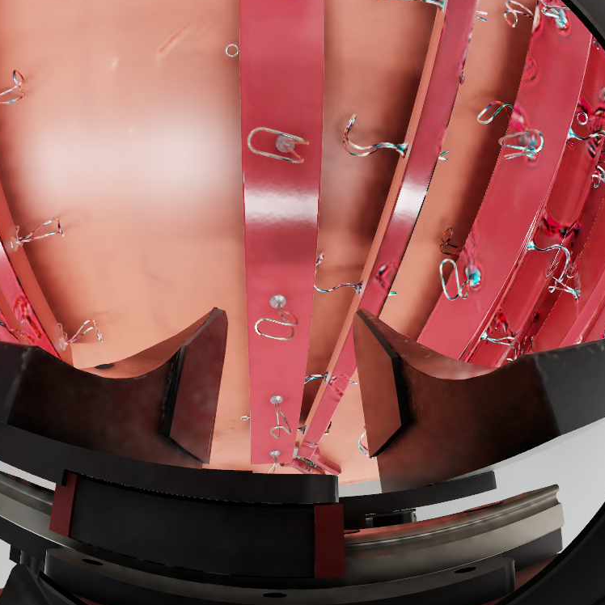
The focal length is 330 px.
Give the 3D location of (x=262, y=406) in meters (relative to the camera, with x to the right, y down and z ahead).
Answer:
(-0.031, 0.084, 0.260)

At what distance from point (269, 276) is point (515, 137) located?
0.171 meters

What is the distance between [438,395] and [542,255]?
0.235m

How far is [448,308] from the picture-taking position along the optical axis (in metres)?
0.227

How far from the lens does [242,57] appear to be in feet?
0.410

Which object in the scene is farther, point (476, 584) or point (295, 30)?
point (295, 30)

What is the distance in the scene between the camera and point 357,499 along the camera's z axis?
70 mm

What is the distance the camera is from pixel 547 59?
0.115 m

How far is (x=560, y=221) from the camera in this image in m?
0.201

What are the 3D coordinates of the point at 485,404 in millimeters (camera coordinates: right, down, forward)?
(30, 17, 47)

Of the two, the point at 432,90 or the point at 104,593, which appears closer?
the point at 104,593

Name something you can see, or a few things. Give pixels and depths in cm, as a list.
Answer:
- red bar [275, 404]: 25.1 cm
- red rail [526, 173]: 15.5 cm

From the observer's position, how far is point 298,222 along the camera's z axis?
17.8cm

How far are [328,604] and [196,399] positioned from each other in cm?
9.0

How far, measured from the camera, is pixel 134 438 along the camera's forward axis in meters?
0.064

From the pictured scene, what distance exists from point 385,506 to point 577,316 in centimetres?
25.4

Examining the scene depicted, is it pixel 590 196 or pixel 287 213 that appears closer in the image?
pixel 287 213

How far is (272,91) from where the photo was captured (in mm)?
137
